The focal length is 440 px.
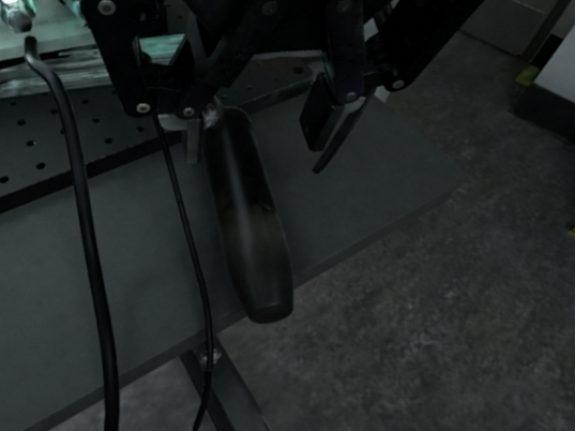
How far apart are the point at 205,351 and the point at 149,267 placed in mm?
884

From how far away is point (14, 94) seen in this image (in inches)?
12.30

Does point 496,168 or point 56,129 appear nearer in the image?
point 56,129

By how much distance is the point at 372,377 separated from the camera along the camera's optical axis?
4.095 ft

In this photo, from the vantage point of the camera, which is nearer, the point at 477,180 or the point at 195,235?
the point at 195,235

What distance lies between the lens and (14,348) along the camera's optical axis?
9.00 inches

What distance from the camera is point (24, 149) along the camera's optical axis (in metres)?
0.286

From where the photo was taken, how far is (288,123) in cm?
36.5

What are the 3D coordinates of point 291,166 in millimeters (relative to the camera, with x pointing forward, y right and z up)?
(338, 1, 38)

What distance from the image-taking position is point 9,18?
0.222 metres

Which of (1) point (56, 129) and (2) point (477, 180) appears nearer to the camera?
(1) point (56, 129)

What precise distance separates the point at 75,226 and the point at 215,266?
3.88 inches

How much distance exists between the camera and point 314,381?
47.87 inches

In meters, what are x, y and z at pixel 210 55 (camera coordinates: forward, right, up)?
(0.154, -0.029, 0.059)

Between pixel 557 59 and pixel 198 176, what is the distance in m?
1.823

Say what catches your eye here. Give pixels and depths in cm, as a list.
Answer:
- black cylinder [265, 279]: 24.0 cm

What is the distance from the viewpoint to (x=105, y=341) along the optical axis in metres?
0.220

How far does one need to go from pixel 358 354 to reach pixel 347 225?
1037mm
